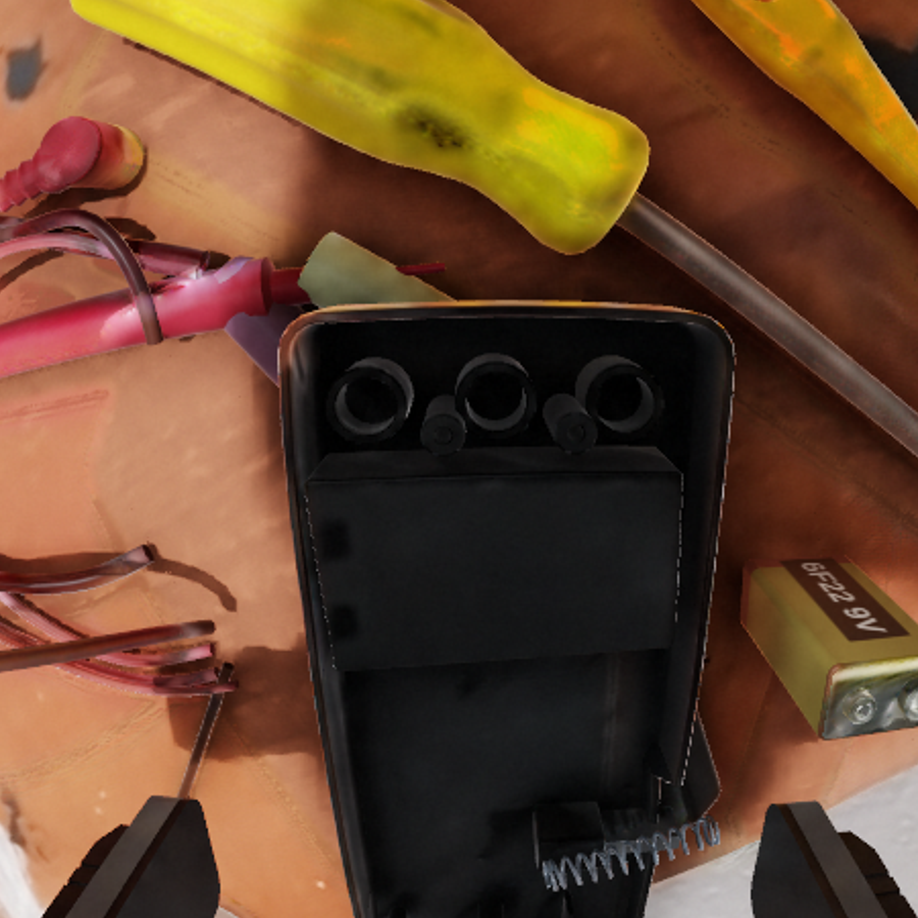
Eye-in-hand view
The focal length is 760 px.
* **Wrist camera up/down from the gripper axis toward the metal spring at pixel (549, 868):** Down.
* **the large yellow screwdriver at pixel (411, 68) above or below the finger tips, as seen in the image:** Above.
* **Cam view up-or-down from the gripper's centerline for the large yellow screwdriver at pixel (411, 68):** Up.
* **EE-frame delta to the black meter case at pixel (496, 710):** 0.1 centimeters right, 0.2 centimeters up, 4.0 centimeters forward.
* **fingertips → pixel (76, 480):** 11.0 centimeters.
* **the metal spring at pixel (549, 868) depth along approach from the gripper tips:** 2.5 centimeters.
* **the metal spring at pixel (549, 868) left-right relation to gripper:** Right.
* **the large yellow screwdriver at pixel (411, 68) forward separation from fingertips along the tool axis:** 1.3 centimeters.
